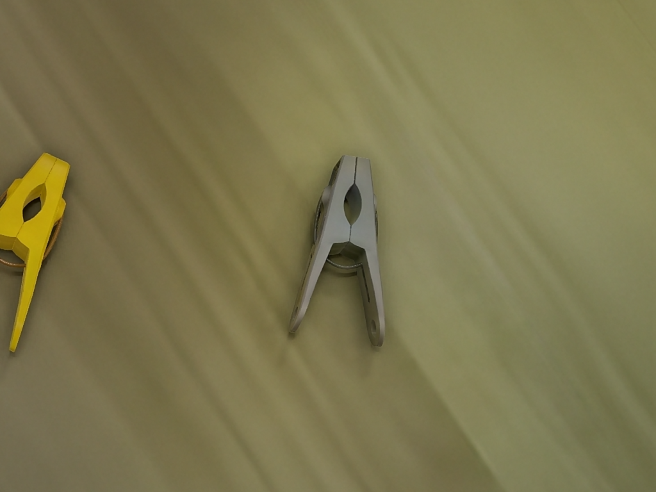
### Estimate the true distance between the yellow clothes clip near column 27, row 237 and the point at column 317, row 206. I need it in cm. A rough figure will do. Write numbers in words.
nine centimetres

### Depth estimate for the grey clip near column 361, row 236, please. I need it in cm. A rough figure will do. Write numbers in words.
fifty-five centimetres

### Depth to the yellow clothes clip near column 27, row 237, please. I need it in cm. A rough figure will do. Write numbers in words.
fifty-two centimetres

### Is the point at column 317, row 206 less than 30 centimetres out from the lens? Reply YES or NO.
NO

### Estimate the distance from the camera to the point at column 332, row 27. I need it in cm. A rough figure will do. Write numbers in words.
fifty-eight centimetres

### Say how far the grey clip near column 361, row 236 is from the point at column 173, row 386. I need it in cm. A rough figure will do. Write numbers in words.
seven centimetres

